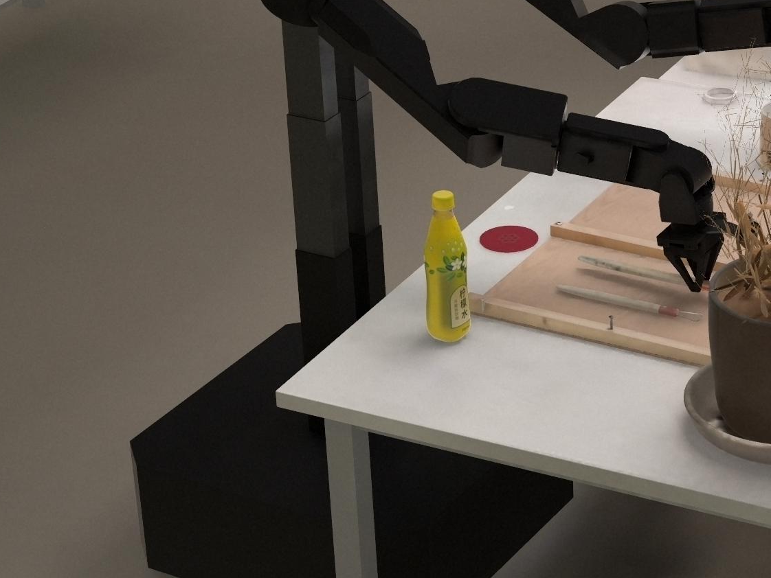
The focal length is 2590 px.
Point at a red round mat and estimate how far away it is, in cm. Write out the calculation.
Location: (494, 240)
Edge pixels: (479, 239), (538, 239)
Size in pixels = 538 - 479 = 59 px
Physical size: about 9.0 cm
Distance = focal length * physical size / size in pixels = 2590 * 9.0 / 59 = 395.1 cm
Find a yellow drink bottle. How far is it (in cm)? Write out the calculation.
Location: (442, 248)
Edge pixels: (426, 274), (466, 272)
Size in pixels = sqrt((466 - 426)^2 + (274 - 272)^2) = 40 px
Physical size: about 5.8 cm
Distance = focal length * physical size / size in pixels = 2590 * 5.8 / 40 = 375.6 cm
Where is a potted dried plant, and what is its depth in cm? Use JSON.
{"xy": [732, 302], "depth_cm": 338.0}
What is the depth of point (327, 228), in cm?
427.3
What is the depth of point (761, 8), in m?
4.050
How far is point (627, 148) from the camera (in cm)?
370.4
